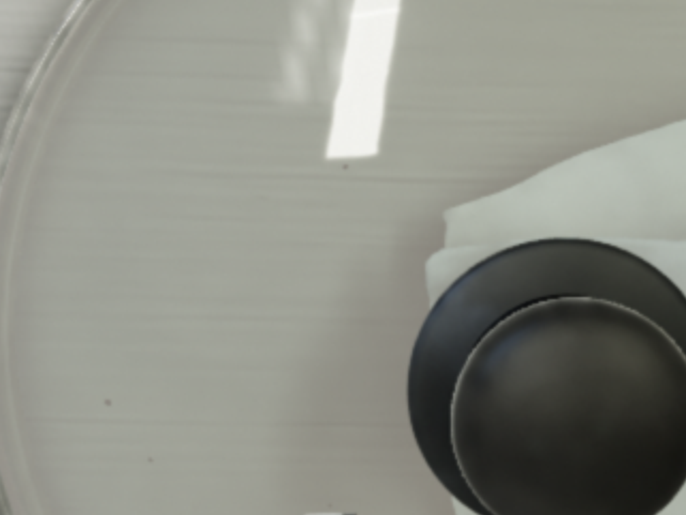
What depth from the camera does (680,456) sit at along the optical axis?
0.717 ft

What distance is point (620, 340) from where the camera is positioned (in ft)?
0.704

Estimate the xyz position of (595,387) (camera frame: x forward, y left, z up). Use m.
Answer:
(0.214, -0.043, -0.022)

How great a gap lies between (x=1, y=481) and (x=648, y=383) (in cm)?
14.1

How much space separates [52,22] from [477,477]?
13.0 cm

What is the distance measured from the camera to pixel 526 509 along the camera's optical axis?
22.1 cm

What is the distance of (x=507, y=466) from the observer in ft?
0.716

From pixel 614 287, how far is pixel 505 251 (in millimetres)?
22

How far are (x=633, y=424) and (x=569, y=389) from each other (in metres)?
0.013

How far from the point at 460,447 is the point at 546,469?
0.016m

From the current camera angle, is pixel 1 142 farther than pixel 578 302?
Yes

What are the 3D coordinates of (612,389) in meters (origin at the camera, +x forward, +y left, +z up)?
(0.214, -0.046, -0.023)

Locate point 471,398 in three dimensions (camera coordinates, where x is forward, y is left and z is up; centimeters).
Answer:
(21.9, -2.3, -2.5)

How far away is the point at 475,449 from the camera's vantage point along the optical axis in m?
0.220

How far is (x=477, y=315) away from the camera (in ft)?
0.779

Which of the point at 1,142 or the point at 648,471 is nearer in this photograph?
the point at 648,471

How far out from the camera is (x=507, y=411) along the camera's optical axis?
216 millimetres

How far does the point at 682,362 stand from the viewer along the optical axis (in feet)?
0.714

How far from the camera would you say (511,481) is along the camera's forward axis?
21.9 centimetres
